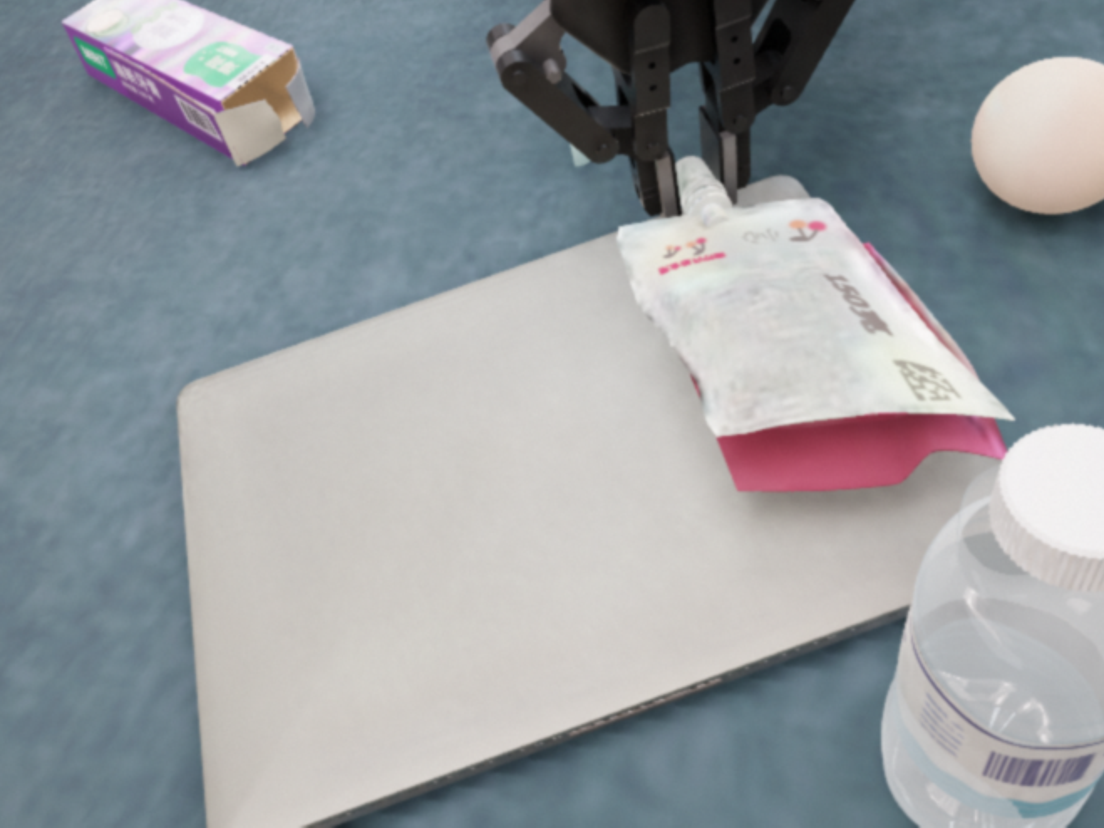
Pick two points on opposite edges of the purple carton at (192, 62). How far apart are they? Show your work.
Physical size ≈ 7.4 cm
Endpoints: (159, 117), (220, 17)
Apparent size = sqrt((220 - 159)^2 + (117 - 17)^2) = 117 px
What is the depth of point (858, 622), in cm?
34.1
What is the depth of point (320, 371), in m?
0.465
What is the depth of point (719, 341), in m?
0.340
